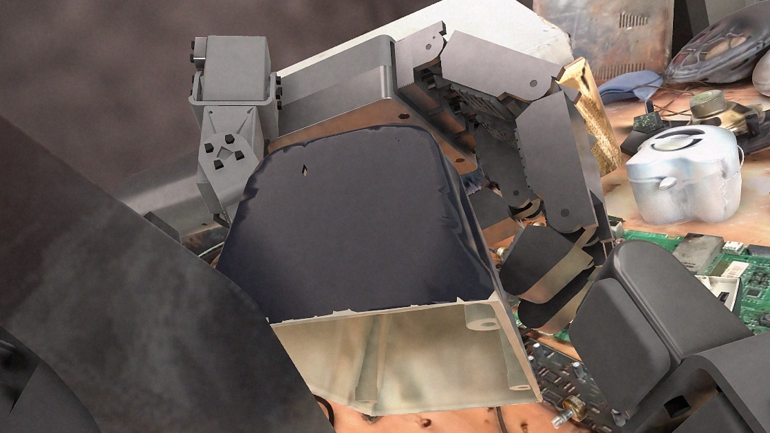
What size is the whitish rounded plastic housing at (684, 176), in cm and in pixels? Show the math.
True span ≈ 9.1 cm
Edges: (683, 126), (686, 218)
Span in the image = √((686 − 683)² + (218 − 126)²) = 92 px
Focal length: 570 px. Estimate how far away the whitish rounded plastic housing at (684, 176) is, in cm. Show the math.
Depth = focal length × true span / span in the image = 570 × 9.1 / 92 = 56.4 cm
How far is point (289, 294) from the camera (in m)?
0.119
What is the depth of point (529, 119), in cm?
20.6
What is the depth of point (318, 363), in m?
0.183
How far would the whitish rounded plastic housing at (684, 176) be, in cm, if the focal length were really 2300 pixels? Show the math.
Depth = focal length × true span / span in the image = 2300 × 9.1 / 92 = 227.5 cm
